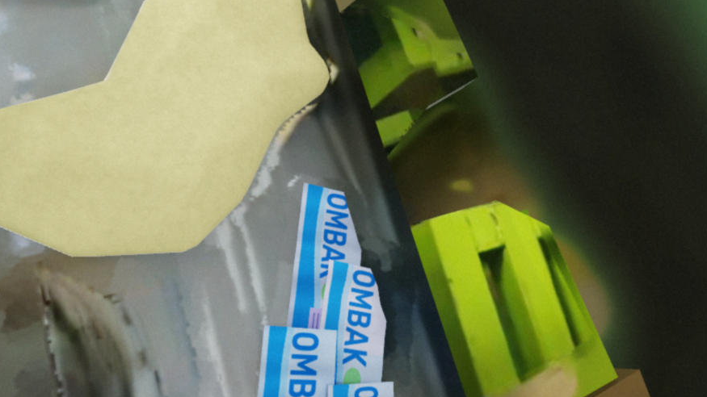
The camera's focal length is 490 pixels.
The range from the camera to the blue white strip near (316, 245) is 20.5 centimeters.
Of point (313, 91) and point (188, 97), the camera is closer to point (188, 97).
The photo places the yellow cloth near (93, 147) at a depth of 16.4 centimeters.
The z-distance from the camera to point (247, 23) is 20.1 centimeters.
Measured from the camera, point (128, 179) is 16.6 centimeters away.
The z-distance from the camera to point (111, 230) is 16.3 centimeters.
